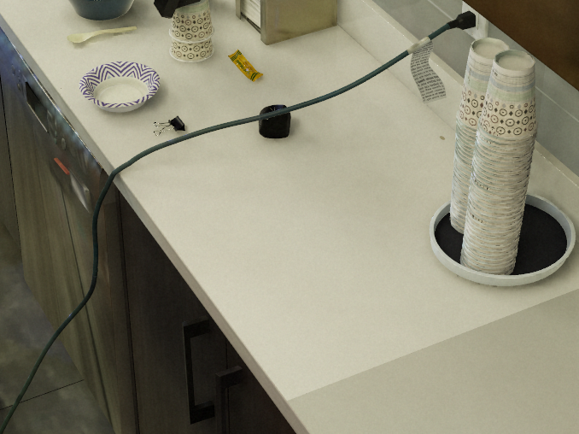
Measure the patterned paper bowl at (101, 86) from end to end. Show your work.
Physical size ≈ 14.8 cm
Opposite edges: (79, 87), (158, 87)
Apparent size = 158 - 79 = 79 px
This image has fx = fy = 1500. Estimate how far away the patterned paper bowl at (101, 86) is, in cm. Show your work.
Distance from the camera = focal length · physical size / apparent size = 1500 · 14.8 / 79 = 281.0 cm
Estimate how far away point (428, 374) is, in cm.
221.1
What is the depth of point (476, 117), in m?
2.32
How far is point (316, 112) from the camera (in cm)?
278.3
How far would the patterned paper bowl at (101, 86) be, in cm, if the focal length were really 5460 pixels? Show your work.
Distance from the camera = focal length · physical size / apparent size = 5460 · 14.8 / 79 = 1022.9 cm
